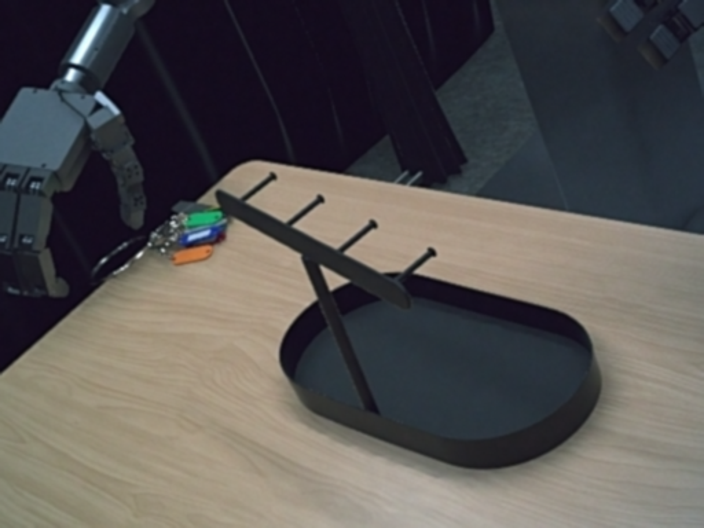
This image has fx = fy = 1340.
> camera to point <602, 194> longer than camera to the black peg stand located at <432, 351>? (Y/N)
Y.
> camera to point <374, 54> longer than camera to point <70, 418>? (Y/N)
Y.
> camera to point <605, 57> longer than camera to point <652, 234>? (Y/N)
Y.
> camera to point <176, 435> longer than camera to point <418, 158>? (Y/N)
N.
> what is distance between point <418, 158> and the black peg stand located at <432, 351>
It comes to 1.50 m.
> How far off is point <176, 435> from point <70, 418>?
About 0.13 m, straight-line.
